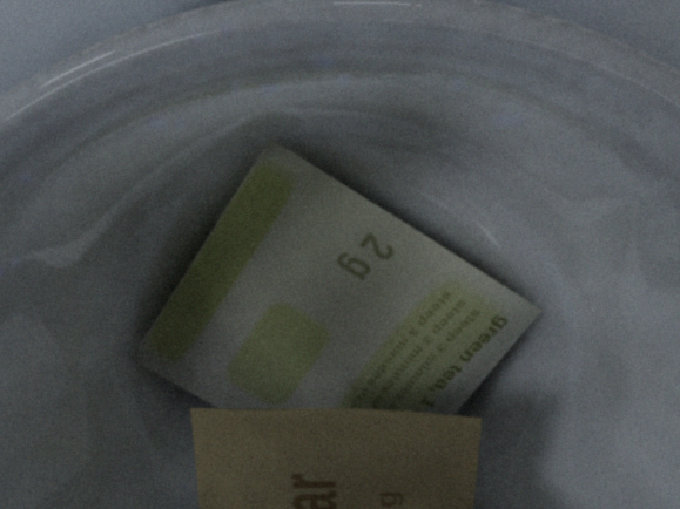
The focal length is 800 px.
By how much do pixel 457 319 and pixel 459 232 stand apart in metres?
0.017

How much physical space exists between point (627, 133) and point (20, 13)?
0.331 feet

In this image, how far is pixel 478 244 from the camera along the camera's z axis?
15.9cm

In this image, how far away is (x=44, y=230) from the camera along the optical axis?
0.118 metres

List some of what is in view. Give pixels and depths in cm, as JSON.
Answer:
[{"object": "green tea packet", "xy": [321, 267], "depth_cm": 15.3}]

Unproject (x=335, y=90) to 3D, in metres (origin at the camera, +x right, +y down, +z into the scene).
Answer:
(-0.001, -0.024, 0.116)

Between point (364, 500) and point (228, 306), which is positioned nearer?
point (364, 500)

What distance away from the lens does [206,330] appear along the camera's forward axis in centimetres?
15.8

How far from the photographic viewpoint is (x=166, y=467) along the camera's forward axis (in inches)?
6.62

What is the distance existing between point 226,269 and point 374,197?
32 millimetres

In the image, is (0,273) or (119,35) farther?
(0,273)

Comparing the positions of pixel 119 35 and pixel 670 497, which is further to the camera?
pixel 670 497

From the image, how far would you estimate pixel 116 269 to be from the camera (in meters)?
0.150

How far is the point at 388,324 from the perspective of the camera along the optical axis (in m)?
0.158

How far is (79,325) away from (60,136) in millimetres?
67

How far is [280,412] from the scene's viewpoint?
0.123m

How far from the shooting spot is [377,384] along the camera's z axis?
163 mm

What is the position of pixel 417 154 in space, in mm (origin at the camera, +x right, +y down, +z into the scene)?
(14, -18, 146)
